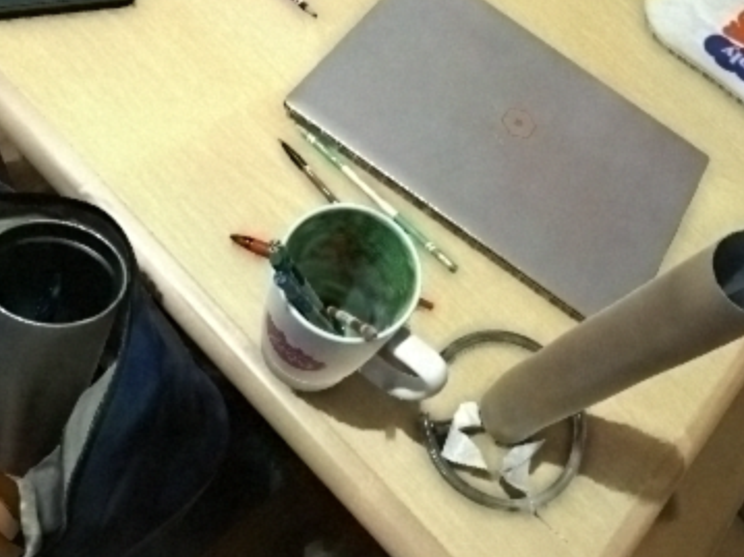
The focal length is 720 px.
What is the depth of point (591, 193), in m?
0.644
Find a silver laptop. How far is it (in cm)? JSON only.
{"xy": [465, 96], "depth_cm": 65.3}
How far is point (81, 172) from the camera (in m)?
0.550
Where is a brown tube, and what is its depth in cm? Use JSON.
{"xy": [689, 295], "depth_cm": 30.9}
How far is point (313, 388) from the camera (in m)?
0.517
